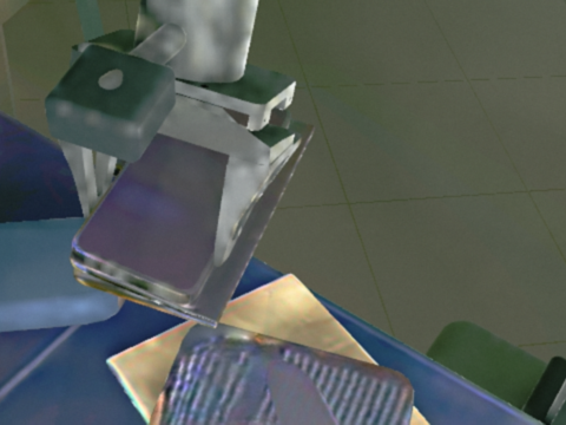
| measured depth of the surface at <129, 210> | 0.497 m |
| measured depth of the surface at <186, 316> | 0.475 m |
| measured depth of the surface at <210, 177> | 0.524 m |
